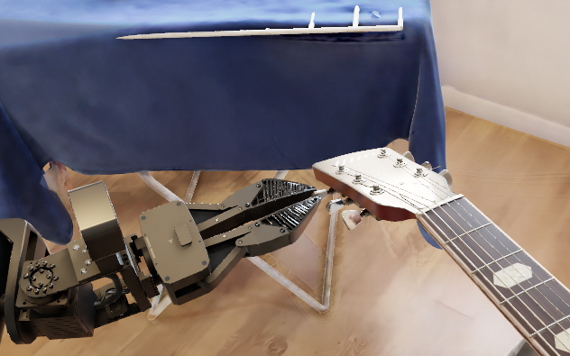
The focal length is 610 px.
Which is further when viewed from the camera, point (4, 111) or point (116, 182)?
point (116, 182)

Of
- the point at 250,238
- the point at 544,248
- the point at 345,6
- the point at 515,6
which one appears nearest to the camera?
the point at 250,238

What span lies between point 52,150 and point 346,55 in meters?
0.594

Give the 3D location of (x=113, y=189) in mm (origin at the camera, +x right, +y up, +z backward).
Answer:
(-531, -36, -1878)

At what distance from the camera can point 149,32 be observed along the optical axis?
3.111ft

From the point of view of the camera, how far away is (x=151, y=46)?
0.966m

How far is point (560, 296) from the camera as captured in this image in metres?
0.405

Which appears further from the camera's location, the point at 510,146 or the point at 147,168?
the point at 510,146

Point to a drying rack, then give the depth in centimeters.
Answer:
[375,28], 88.8 centimeters

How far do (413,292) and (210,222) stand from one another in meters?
1.012

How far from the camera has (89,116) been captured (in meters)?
1.073

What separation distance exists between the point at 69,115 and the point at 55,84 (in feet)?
0.220

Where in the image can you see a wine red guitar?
(429, 194)

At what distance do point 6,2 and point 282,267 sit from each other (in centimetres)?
91.4

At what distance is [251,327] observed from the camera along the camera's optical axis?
4.857 ft

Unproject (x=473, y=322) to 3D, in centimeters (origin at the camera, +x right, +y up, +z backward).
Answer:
(43.3, -33.3, -140.2)

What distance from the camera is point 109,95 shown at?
1.038 meters

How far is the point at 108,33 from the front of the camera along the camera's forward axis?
95.5 cm

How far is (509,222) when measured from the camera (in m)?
1.591
